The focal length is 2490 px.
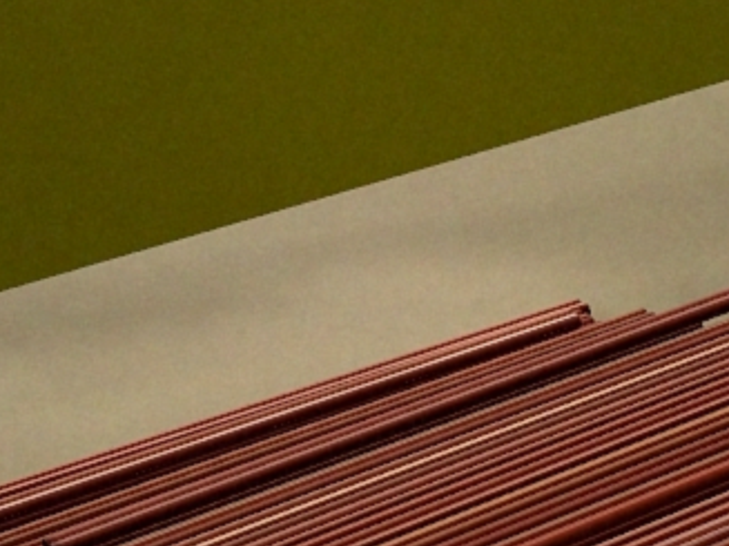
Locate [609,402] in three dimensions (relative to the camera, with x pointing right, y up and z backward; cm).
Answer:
(3.8, -2.0, -39.0)

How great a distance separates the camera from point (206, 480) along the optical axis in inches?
15.19

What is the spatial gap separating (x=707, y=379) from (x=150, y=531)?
3.56 inches

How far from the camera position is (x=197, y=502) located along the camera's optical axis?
0.381 metres

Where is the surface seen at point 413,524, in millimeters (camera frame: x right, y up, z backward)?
(7, -36, -358)

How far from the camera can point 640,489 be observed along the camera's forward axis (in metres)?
0.350

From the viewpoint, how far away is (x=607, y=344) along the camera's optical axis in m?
0.413

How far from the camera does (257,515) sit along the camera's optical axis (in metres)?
0.370

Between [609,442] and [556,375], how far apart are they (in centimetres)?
3.6

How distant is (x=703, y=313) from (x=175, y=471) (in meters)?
0.093

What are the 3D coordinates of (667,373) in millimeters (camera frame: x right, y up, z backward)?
(49, -16, -398)

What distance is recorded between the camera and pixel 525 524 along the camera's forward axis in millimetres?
345

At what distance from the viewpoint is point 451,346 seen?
439 millimetres

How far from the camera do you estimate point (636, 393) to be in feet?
1.285

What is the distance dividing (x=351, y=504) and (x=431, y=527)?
2.2 centimetres

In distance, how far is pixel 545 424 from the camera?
38.5 cm
